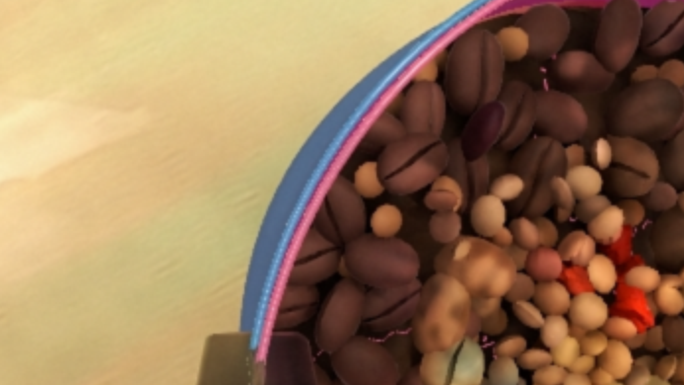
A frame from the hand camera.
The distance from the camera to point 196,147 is 24.3 cm.
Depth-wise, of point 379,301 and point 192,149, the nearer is point 379,301.
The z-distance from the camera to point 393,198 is 16.1 cm.
